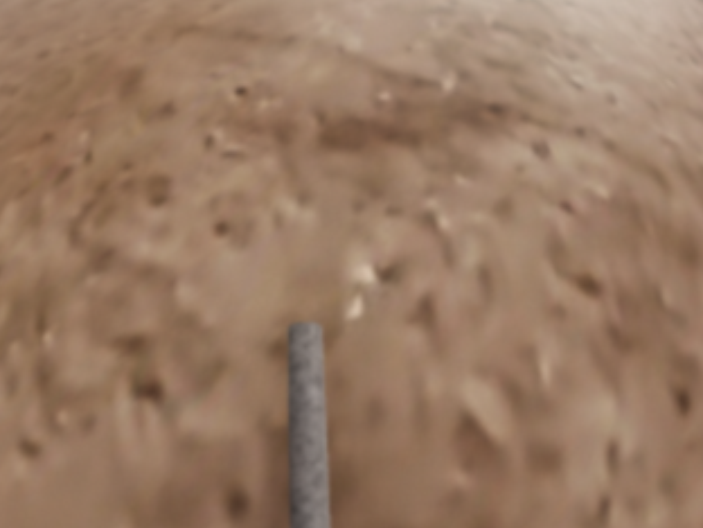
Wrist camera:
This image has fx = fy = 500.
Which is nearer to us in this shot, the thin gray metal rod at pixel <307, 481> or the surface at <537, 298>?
It's the thin gray metal rod at pixel <307, 481>.
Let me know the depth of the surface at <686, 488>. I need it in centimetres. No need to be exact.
Its depth is about 14 centimetres.
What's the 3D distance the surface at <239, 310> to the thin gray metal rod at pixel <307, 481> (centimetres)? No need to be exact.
It's about 8 centimetres.
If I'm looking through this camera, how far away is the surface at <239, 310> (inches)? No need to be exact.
Roughly 7 inches from the viewpoint.
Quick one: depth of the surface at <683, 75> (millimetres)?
Its depth is about 319 millimetres.
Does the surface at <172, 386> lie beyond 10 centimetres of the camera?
Yes.
